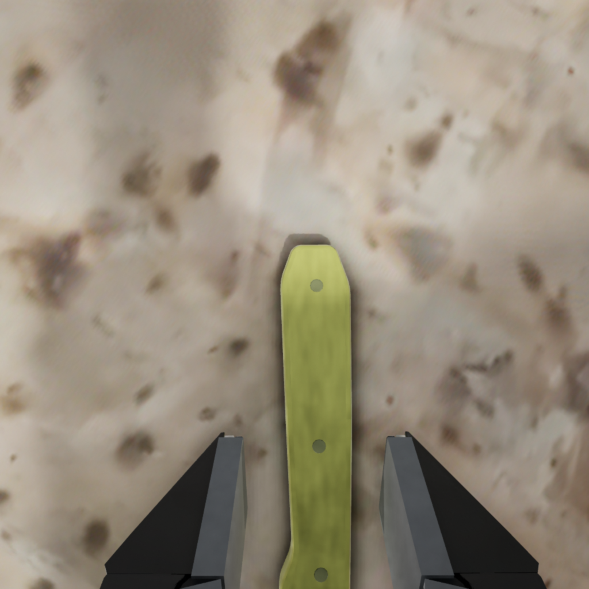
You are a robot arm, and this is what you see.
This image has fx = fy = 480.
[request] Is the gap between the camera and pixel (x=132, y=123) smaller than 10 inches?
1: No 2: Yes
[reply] 2
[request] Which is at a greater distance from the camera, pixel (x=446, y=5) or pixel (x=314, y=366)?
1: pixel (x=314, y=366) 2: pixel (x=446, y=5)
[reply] 2
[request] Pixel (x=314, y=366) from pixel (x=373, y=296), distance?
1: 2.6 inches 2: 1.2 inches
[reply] 2
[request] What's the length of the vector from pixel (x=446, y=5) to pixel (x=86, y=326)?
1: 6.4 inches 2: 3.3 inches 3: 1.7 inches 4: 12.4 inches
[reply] 1
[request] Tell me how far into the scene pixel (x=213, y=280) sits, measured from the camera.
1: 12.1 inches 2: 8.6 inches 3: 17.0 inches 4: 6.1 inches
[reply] 4
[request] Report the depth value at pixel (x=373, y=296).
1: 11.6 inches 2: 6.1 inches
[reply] 2
